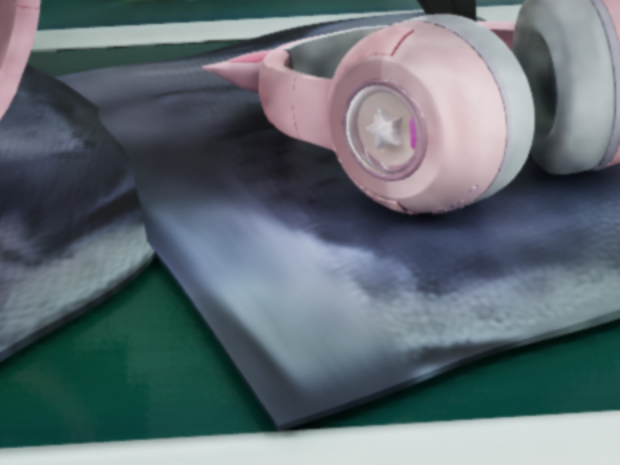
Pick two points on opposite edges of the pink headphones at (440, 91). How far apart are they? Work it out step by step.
True size ≈ 8.5 cm
Opposite edges: (425, 16), (463, 206)
Size in the image = sqrt((463 - 425)^2 + (206 - 16)^2) = 194 px
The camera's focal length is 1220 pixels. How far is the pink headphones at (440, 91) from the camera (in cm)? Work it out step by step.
Distance = focal length * true size / size in the image = 1220 * 8.5 / 194 = 53.5 cm
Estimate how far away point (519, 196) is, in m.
0.57
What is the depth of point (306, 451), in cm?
41.7
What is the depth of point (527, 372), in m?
0.46
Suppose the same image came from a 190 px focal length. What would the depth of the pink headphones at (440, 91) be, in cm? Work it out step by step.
Distance = focal length * true size / size in the image = 190 * 8.5 / 194 = 8.3 cm
